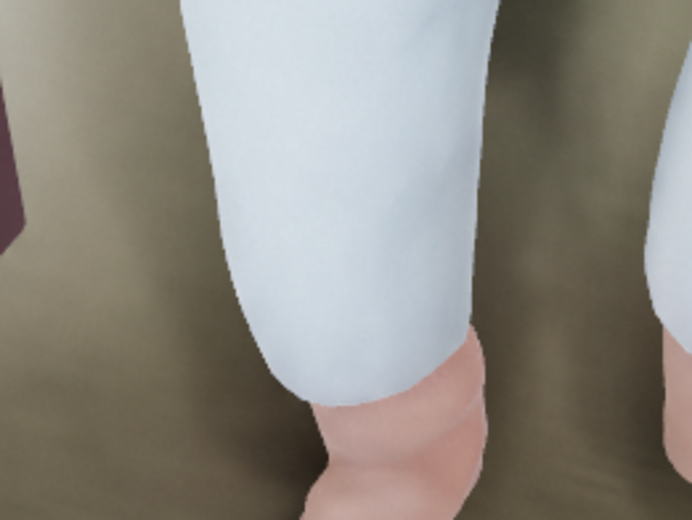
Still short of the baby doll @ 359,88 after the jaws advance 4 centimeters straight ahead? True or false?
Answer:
true
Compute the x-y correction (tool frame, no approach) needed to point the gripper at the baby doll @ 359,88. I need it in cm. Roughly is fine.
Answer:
2 left / 2 down
